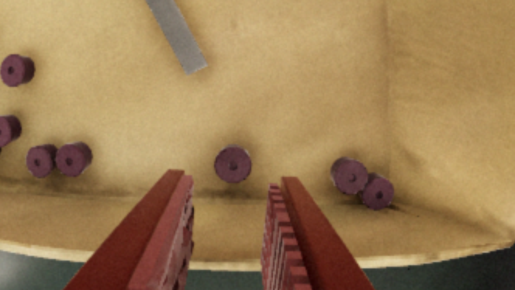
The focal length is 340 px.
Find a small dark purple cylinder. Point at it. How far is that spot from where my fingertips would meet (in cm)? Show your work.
Where the fingertips would meet: pixel (230, 219), depth ≈ 8.0 cm
Small dark purple cylinder: pixel (228, 168), depth ≈ 11.8 cm
Ahead = object depth − fingertip depth = 11.8 − 8.0 = 3.8 cm
Right of the fingertips ≈ 0.0 cm
Down from the fingertips ≈ -1.3 cm
Straight-line distance = √(ahead² + right² + down²) = √(3.8² + 0.0² + (-1.3)²) = 4.0 cm
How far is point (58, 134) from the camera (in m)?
0.13
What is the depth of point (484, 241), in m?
0.09
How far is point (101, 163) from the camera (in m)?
0.13
